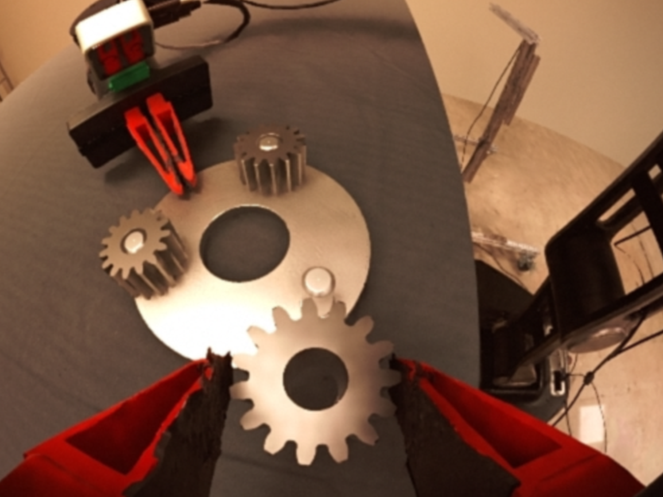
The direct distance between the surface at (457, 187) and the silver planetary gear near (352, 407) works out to 7.3 inches.
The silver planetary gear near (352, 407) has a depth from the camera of 2.5 inches.
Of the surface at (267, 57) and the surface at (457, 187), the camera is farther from the surface at (267, 57).
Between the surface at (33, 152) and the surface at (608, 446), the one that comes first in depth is the surface at (33, 152).
